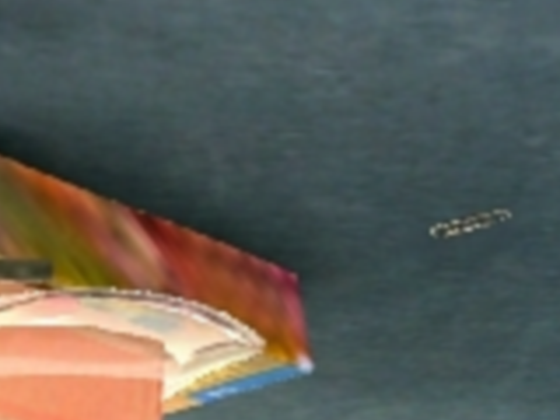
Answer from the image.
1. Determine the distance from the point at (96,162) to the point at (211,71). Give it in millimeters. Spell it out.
Sixty-four millimetres.
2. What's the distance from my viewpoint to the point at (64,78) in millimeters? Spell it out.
Three hundred forty-five millimetres.
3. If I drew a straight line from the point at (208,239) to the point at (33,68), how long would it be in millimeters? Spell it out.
One hundred fourteen millimetres.
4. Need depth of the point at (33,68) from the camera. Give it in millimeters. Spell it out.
Three hundred forty millimetres.
